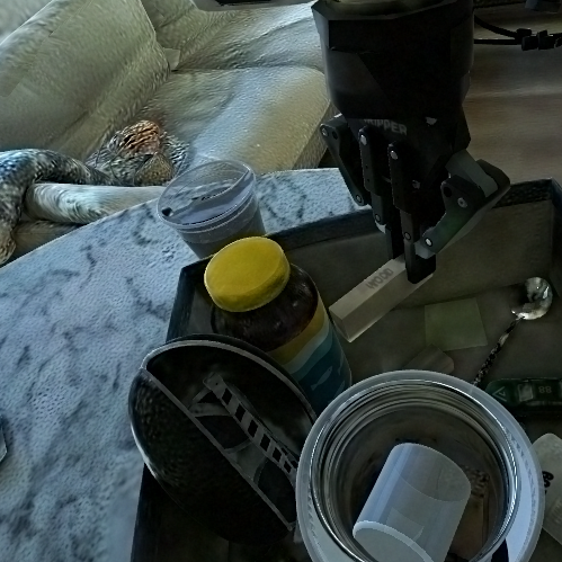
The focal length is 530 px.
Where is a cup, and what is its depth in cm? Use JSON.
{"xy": [226, 174], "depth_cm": 52.8}
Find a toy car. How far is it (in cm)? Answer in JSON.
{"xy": [509, 391], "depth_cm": 40.1}
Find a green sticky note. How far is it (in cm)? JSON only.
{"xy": [443, 327], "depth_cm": 46.7}
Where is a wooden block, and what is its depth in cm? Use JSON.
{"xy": [391, 290], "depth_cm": 34.0}
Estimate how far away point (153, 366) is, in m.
0.32
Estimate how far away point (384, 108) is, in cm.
24.5
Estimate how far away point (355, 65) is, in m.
0.23
